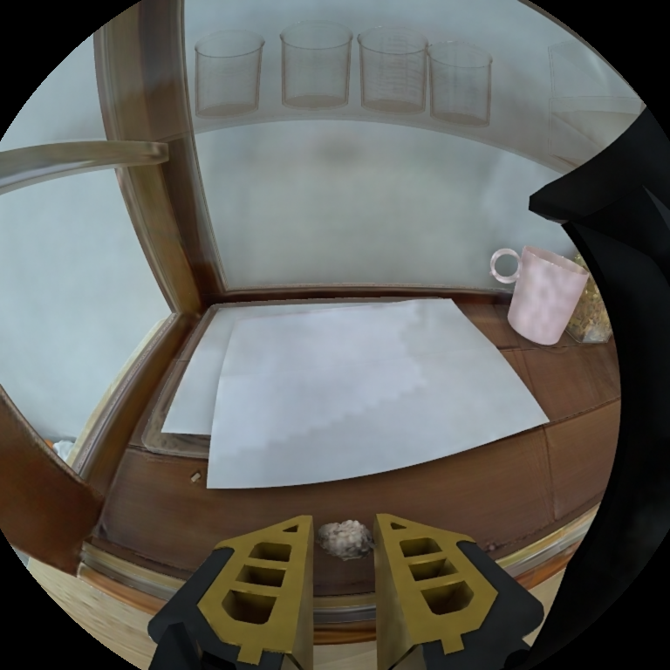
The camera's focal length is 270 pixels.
[request] For the paper sheet near (422, 368), what's the left/right correction for the gripper? Give it in centimeters. Digits only. Count right as positive.
[reply] +5.9
[request] For the pink mug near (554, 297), what's the left/right correction for the gripper? Give it in centimeters. Digits only. Count right as positive.
[reply] +21.2
[request] For the clear tray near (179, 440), what's the left/right correction for the gripper? Give it in centimeters. Digits only. Positive means right.
[reply] -9.6
[request] Forward distance along the gripper's axis, fingertips to the paper sheet near (422, 368)? Give it in centimeters. Digits only.
[reply] 10.7
[request] fingertips to the pink mug, forward component along the gripper's pointing direction only? Give it in centimeters. Digits only.
[reply] 13.5
